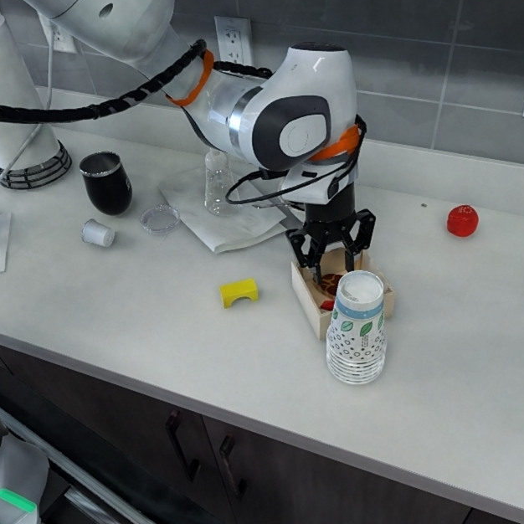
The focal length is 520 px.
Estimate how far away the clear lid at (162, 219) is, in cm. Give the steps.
True size ≈ 8.6 cm
Edges: (139, 219), (180, 219)
Size in the image = 180 - 139 = 41 px
Depth = focal length · true size / size in the image = 520 · 8.6 / 41 = 109.1 cm
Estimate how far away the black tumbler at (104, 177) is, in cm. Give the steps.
True size ≈ 13.1 cm
Edges: (96, 152), (117, 215)
Size in the image = √((117 - 96)² + (215 - 152)²) = 66 px
Depth = focal length · true size / size in the image = 520 · 13.1 / 66 = 103.2 cm
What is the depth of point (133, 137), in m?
1.27
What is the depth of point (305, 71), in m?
0.60
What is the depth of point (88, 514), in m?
0.66
